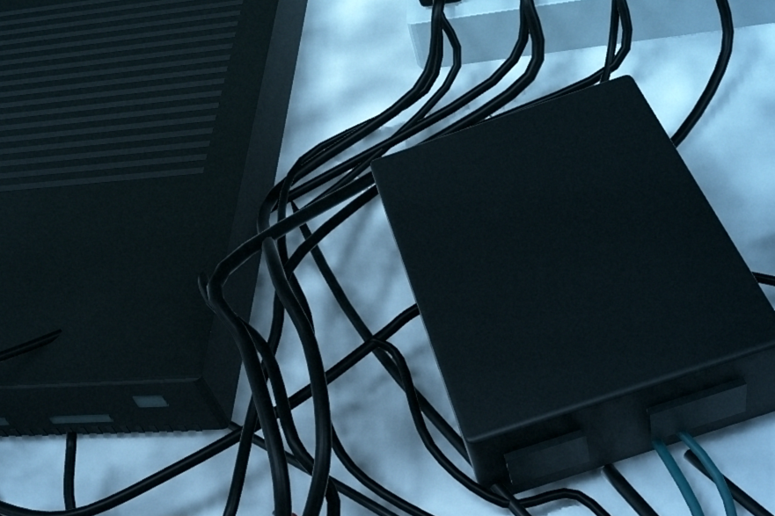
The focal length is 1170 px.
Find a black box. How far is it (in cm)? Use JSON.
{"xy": [635, 306], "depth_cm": 45.6}
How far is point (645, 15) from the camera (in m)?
0.603
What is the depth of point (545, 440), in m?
0.447
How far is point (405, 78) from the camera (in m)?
0.644
